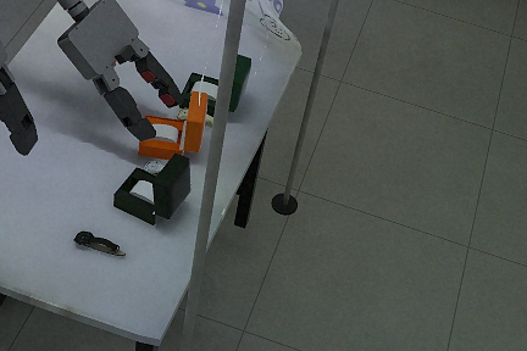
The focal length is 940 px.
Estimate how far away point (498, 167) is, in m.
3.40
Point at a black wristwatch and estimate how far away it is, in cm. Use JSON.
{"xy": [111, 246], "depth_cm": 198.4}
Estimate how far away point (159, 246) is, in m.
2.03
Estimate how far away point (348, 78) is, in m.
3.60
